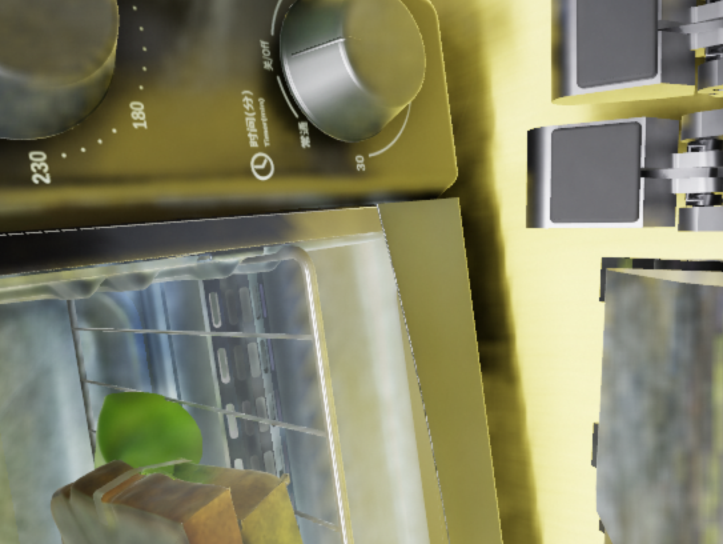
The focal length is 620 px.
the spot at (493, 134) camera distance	203 mm
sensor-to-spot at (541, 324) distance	200 mm
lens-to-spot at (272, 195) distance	142 mm
